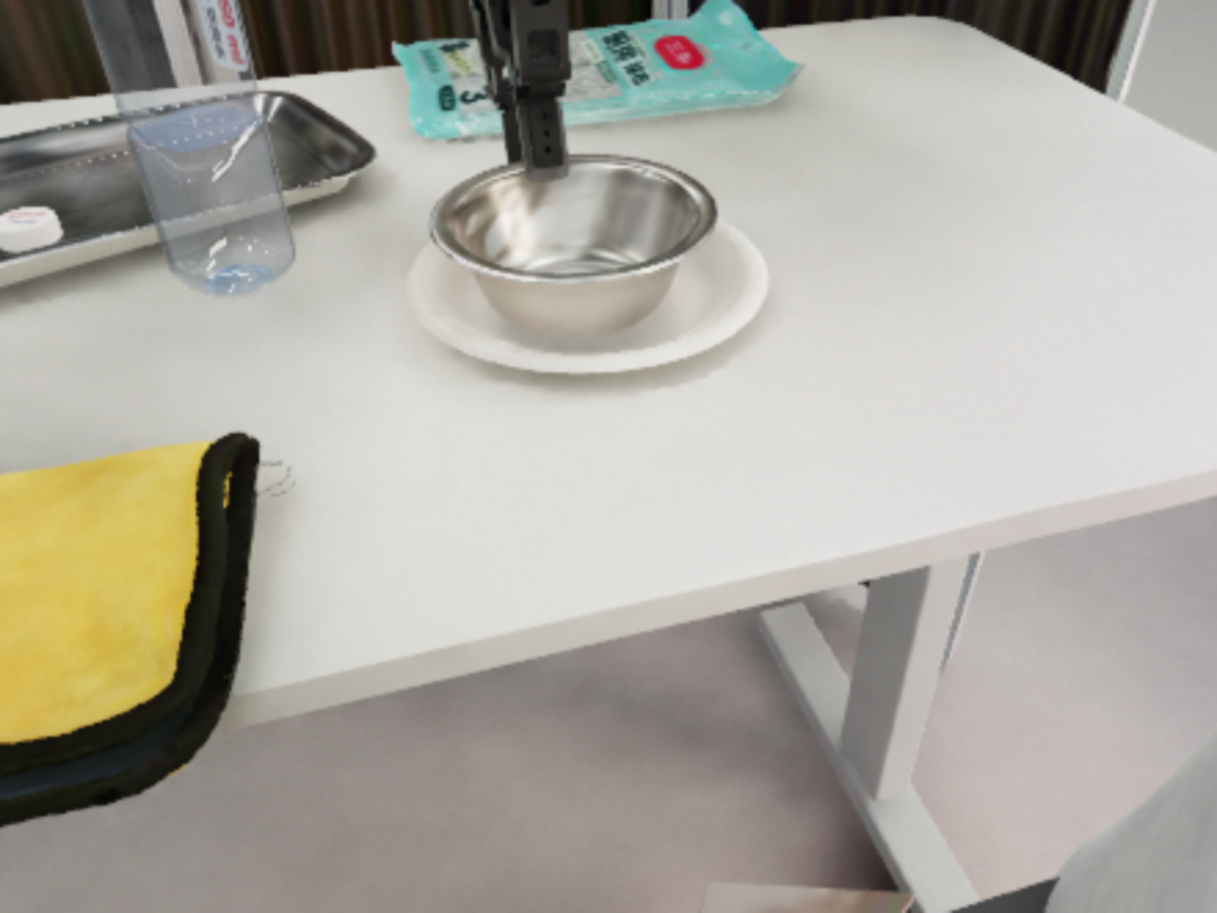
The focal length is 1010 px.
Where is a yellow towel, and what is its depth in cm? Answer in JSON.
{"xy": [111, 660], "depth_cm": 31.2}
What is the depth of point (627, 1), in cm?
105.9
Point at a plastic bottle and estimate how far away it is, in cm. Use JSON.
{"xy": [205, 78], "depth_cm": 44.5}
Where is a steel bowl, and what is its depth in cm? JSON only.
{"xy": [569, 233], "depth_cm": 53.5}
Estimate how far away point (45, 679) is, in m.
0.307
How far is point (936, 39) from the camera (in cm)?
84.7
